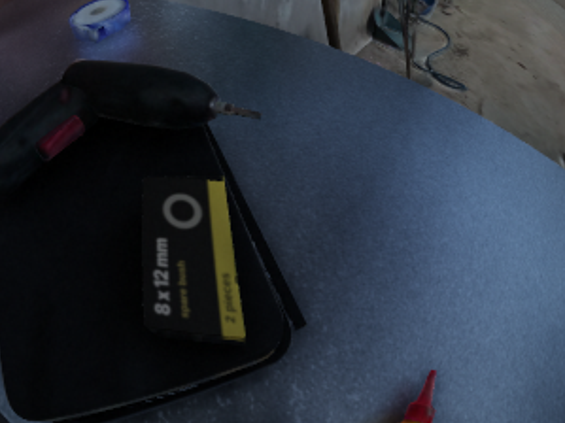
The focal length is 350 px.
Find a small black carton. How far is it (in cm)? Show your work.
Location: (184, 233)
Endpoints: (141, 263), (233, 259)
Apparent size = sqrt((233 - 141)**2 + (263 - 259)**2) = 92 px
True size ~ 4.5 cm
Depth = focal length * true size / apparent size = 350 * 4.5 / 92 = 17.1 cm
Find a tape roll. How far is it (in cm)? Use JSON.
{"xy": [116, 14], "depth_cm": 40.9}
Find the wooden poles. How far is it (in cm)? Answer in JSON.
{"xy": [327, 2], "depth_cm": 56.5}
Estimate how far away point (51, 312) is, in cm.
17.7
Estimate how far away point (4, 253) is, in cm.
19.3
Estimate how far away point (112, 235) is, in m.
0.202
